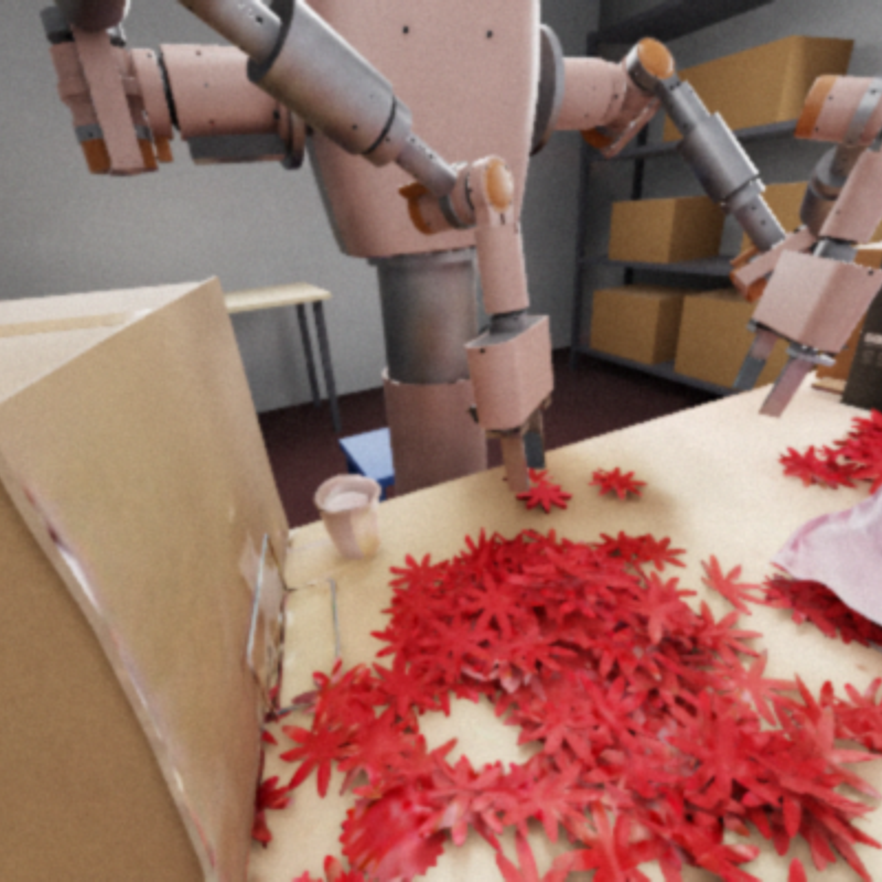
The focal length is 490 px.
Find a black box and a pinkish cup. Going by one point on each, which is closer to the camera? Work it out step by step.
Black box: at (880, 362), depth ≈ 72.9 cm
Pinkish cup: at (349, 539), depth ≈ 51.3 cm
Comparison: 51.3 < 72.9
Closer: pinkish cup
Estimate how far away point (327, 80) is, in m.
0.339
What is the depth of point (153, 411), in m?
0.265
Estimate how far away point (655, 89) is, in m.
0.764
